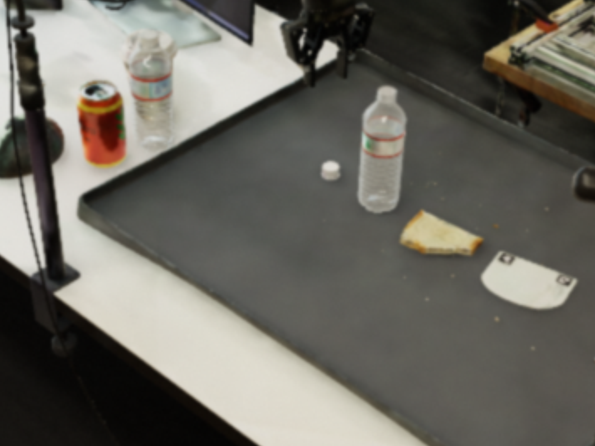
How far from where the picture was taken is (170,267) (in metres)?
1.75

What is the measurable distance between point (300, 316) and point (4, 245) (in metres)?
0.43

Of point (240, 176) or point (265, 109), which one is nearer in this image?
point (240, 176)

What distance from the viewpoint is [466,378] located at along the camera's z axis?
161.4 cm

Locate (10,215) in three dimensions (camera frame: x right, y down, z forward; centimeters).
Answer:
(-41.0, -1.0, 186.1)

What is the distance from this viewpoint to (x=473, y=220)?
1872mm

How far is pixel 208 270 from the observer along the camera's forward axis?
1769 millimetres

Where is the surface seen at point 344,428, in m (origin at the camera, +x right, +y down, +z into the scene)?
(0.057, 0.248, 1.546)

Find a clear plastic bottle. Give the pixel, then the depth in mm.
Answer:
(161, 138), 1971 mm

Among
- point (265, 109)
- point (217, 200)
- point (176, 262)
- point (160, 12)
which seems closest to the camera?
point (176, 262)

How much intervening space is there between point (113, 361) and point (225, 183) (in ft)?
2.87

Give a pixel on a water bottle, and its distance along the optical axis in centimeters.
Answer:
(386, 178), 183.7 centimeters

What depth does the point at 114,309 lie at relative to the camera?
67.20 inches

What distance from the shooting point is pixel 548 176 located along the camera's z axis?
6.443 feet

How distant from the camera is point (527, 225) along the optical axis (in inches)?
73.47

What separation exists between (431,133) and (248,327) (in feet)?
1.76

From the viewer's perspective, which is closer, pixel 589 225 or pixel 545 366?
pixel 545 366

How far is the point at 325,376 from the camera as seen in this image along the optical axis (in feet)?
5.30

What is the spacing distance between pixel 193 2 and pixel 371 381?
2.642ft
